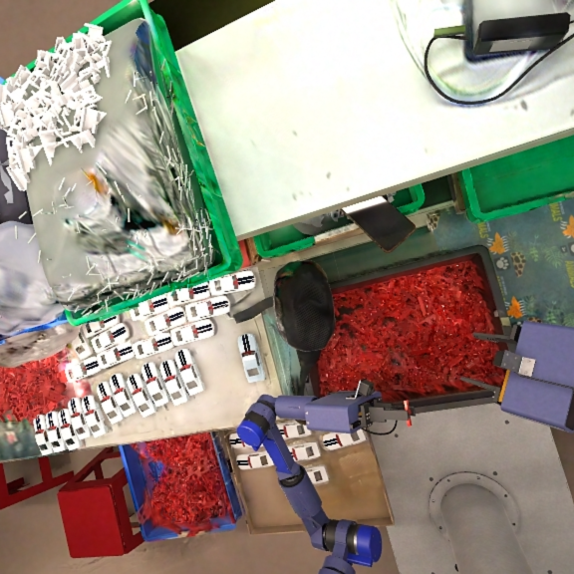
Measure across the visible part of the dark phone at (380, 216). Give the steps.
Real size ~ 7.8 cm
Edge pixels: (365, 233), (392, 204)
Size in pixels = sqrt((392 - 365)**2 + (233 - 204)**2) = 40 px
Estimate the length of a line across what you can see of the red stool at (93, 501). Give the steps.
Real size ~ 40.4 cm
Edge pixels: (84, 466), (109, 555)
Size in pixels = sqrt((109 - 84)**2 + (555 - 466)**2) = 92 px
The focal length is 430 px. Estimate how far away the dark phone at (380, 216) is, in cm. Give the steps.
Depth = focal length * real size / size in pixels = 430 * 7.8 / 40 = 83.8 cm
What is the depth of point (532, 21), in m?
0.59
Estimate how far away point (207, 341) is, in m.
1.21
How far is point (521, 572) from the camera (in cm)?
96.4
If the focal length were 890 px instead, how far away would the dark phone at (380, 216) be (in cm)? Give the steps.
Depth = focal length * real size / size in pixels = 890 * 7.8 / 40 = 173.6 cm
